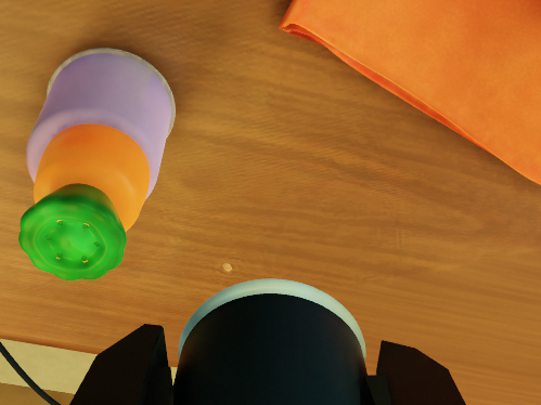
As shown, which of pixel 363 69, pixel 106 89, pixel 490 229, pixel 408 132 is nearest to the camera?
pixel 106 89

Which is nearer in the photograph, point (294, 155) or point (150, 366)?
point (150, 366)

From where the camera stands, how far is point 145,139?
25.9 centimetres

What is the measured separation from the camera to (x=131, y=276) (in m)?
0.35

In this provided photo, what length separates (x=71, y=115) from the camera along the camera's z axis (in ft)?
0.83

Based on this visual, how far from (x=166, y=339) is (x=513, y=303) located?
0.17m

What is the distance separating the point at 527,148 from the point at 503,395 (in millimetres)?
163

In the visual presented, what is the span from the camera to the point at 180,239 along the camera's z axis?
34.1cm

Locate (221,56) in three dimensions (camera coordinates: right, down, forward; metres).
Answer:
(-0.018, -0.055, 0.289)

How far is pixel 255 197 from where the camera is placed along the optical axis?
1.075 feet

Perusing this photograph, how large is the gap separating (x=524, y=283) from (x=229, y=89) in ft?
0.55

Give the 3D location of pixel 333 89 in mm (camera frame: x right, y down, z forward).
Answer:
(24, -44, 297)

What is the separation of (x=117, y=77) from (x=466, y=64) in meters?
0.13

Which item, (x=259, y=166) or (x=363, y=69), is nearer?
(x=363, y=69)

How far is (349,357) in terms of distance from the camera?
116mm

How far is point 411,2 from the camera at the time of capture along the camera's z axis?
26.8 centimetres

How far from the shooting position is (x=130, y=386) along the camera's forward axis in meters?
0.11
